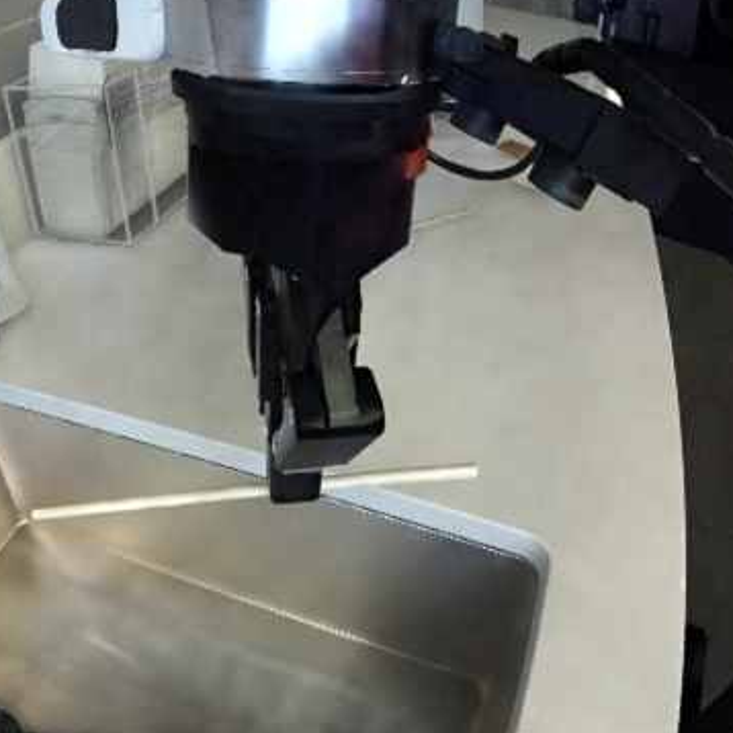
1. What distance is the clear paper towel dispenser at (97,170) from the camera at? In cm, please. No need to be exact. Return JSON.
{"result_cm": 57}
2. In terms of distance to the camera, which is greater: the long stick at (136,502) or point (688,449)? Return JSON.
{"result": "point (688,449)"}
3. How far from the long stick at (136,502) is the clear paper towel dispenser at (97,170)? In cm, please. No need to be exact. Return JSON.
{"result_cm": 39}
